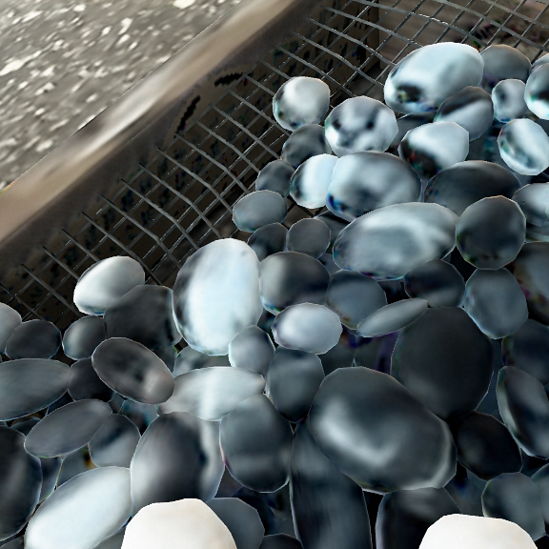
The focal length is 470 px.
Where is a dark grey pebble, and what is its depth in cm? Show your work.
Pixel: (496, 246)
Edges: (459, 251), (524, 215)
Span in pixels = √((524 − 459)² + (251 − 215)²) = 74 px
Actual span ≈ 1.7 cm
Distance = focal length × actual span / span in pixels = 470 × 1.7 / 74 = 10.8 cm
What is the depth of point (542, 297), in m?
0.104
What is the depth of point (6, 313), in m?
0.136
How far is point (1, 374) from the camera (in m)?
0.125
